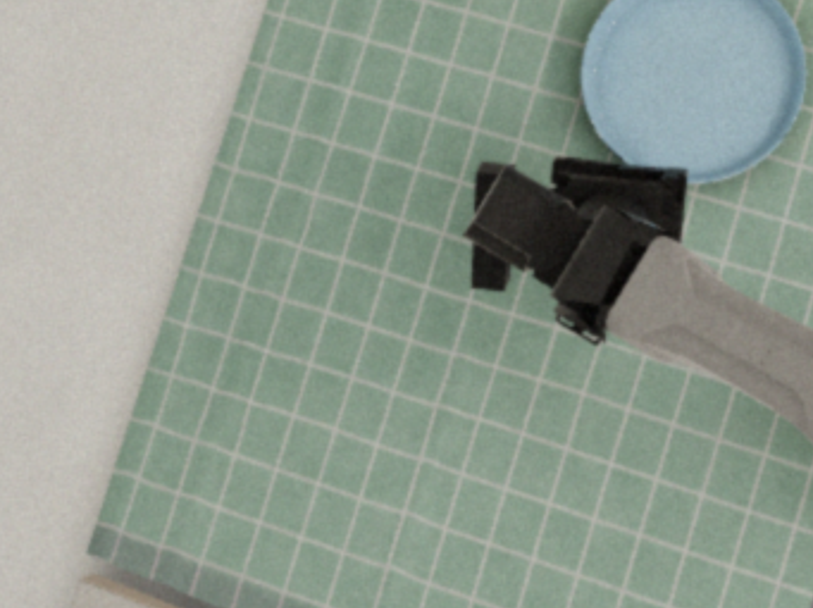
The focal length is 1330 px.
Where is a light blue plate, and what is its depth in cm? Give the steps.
Position in the image: (661, 39)
Edge pixels: (582, 75), (805, 75)
Apparent span = 805 - 582 = 223 px
Actual span ≈ 18.3 cm
Distance = focal length × actual span / apparent span = 1330 × 18.3 / 223 = 109.1 cm
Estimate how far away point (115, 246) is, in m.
1.031
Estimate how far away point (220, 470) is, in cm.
115.0
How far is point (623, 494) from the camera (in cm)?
110.1
